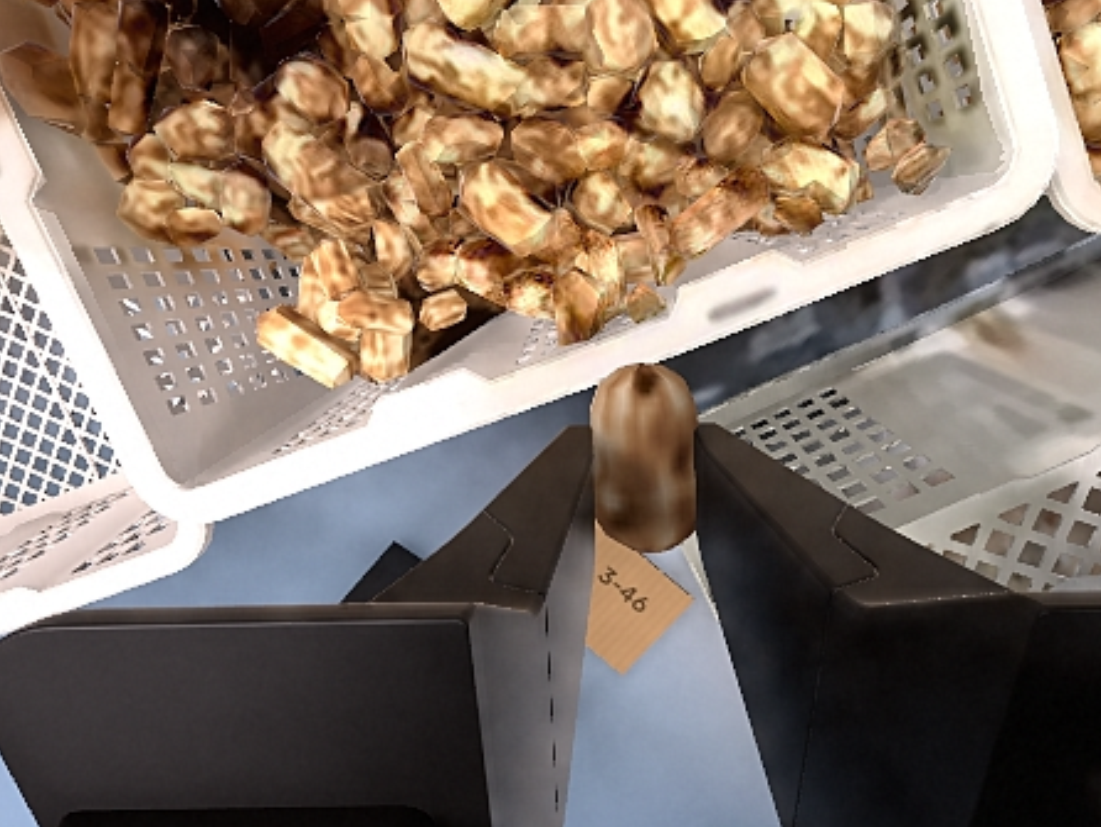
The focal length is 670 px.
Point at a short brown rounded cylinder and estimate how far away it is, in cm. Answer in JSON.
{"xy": [648, 519], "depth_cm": 10.3}
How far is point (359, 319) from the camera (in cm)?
23.6
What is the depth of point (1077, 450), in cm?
25.5
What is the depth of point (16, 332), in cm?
44.6
